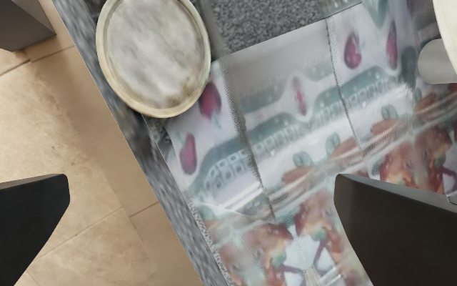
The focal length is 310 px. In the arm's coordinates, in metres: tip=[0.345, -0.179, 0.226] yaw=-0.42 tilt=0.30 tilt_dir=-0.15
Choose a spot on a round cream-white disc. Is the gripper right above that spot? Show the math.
Round cream-white disc: pixel (170, 78)
Spot straight below the gripper: (159, 129)
Gap right in the image: about 0.009 m
Gap up in the image: about 0.044 m
Image right, in the arm's axes = (cos(yaw), sin(yaw)) = (cos(-0.42), sin(-0.42)) = (0.913, -0.408)
Image up, in the arm's axes = (-sin(yaw), cos(yaw)) = (0.408, 0.913)
Move = gap right * image right + gap up * image up = 0.009 * (0.913, -0.408) + 0.044 * (0.408, 0.913) = (0.026, 0.036) m
Target = tip + move = (0.345, -0.179) + (0.026, 0.036) = (0.371, -0.143) m
Length of the move = sqrt(0.026^2 + 0.036^2) = 0.044 m
Lined up (within 0.02 m)? 0.044 >= 0.02, so no
